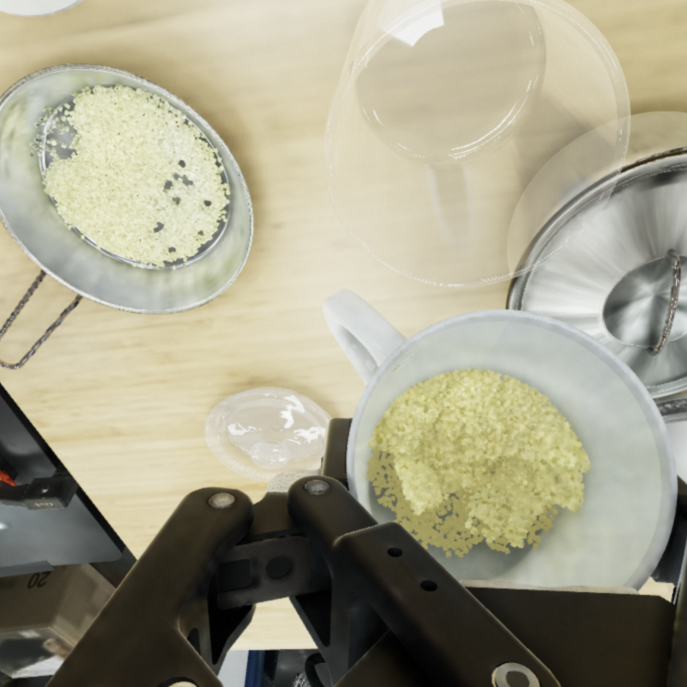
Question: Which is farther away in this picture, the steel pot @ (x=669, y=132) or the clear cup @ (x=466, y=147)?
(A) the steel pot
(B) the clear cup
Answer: (B) the clear cup

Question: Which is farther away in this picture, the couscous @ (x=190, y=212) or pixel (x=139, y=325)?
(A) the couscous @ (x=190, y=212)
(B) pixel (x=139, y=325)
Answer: (B) pixel (x=139, y=325)

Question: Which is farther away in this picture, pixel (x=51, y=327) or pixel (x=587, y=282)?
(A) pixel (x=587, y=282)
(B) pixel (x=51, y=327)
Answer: (B) pixel (x=51, y=327)

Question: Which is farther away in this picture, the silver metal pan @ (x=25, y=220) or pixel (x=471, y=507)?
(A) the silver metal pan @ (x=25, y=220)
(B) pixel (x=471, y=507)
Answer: (A) the silver metal pan @ (x=25, y=220)

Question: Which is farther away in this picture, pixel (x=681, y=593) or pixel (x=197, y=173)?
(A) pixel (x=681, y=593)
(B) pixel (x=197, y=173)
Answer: (B) pixel (x=197, y=173)

